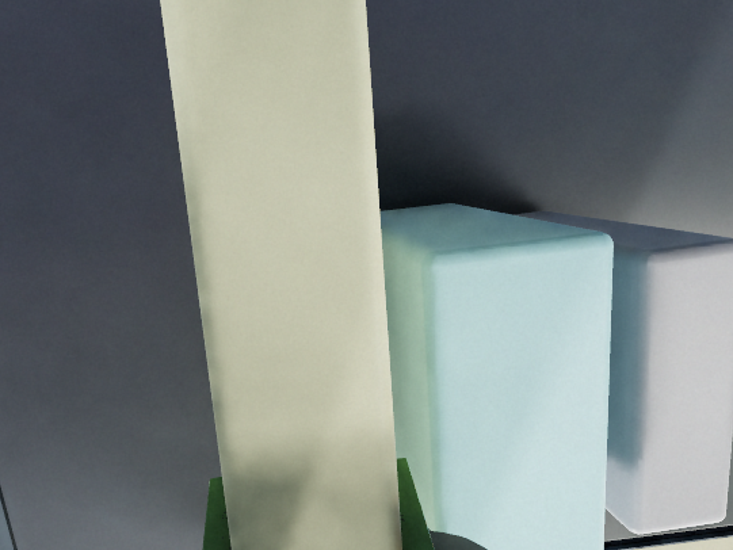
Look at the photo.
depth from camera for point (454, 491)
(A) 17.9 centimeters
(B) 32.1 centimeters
(A) 17.9 centimeters
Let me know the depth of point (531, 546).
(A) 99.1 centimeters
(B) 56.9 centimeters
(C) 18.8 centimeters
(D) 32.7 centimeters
(C) 18.8 centimeters
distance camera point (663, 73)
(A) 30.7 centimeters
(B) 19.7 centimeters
(A) 30.7 centimeters
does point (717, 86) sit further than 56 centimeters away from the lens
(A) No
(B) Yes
(A) No
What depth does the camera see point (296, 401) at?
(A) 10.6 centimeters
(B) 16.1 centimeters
(A) 10.6 centimeters
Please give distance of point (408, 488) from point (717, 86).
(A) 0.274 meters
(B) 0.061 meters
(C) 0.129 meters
(A) 0.274 meters
